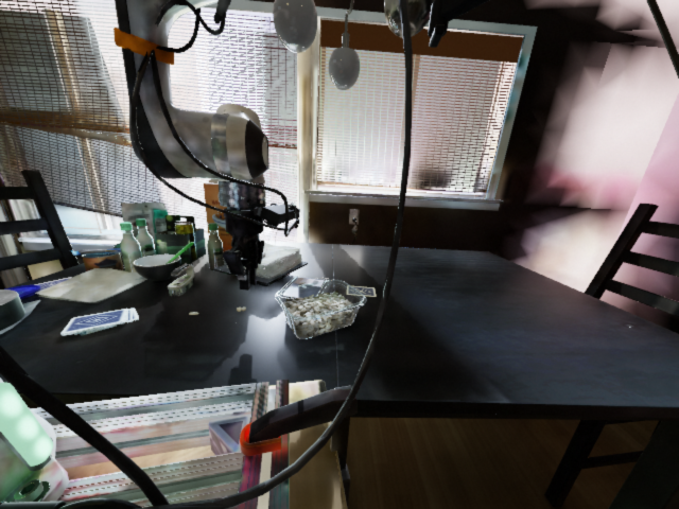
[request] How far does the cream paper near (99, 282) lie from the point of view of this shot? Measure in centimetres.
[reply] 65.6
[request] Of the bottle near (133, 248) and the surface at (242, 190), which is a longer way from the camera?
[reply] bottle near (133, 248)
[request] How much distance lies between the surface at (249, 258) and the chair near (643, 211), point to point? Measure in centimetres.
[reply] 149.4
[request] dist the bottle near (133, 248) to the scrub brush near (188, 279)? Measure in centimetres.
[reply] 22.5
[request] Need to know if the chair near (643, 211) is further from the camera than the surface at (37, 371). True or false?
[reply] true
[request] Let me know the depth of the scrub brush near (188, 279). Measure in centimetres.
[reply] 67.4
